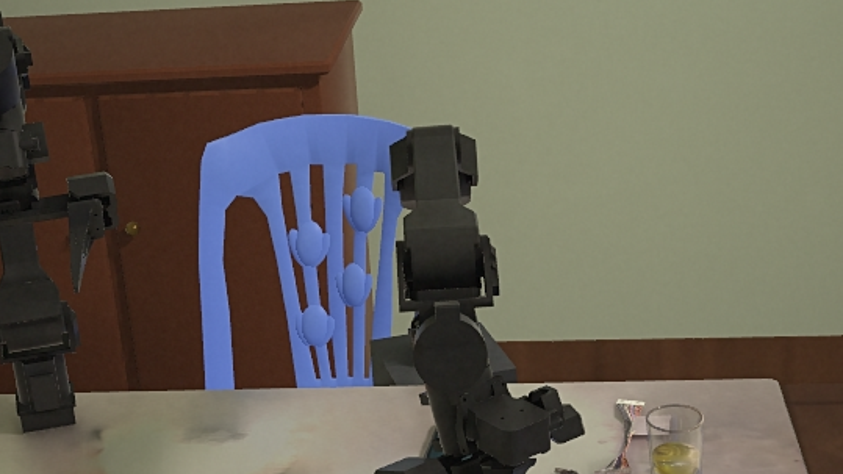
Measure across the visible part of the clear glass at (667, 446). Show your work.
Physical size ~ 5.0 cm
Endpoints: (649, 446), (701, 446)
Apparent size = 701 - 649 = 52 px
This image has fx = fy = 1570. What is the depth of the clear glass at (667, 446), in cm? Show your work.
Depth = focal length * physical size / apparent size = 1570 * 5.0 / 52 = 151.0 cm
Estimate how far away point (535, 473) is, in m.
1.576
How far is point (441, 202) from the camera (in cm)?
133.4
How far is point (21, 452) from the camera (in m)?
1.704
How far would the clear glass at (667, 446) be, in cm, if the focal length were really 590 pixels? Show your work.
Depth = focal length * physical size / apparent size = 590 * 5.0 / 52 = 56.7 cm
